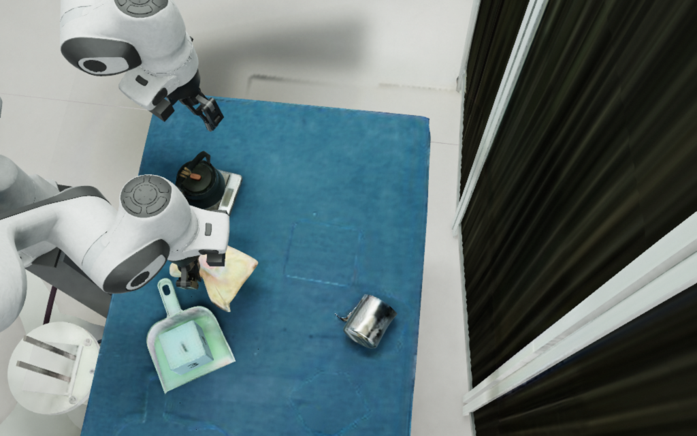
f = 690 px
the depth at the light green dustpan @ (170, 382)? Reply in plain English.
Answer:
It's roughly 1287mm from the lens.
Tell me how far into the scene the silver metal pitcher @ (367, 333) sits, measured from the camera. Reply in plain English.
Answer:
Looks like 1246mm.
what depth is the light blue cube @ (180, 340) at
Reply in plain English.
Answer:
Looks like 1242mm.
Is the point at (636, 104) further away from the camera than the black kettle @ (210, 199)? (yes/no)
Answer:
no
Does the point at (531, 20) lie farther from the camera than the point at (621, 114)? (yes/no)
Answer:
yes
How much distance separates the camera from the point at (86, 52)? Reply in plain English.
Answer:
Somewhere near 979mm.
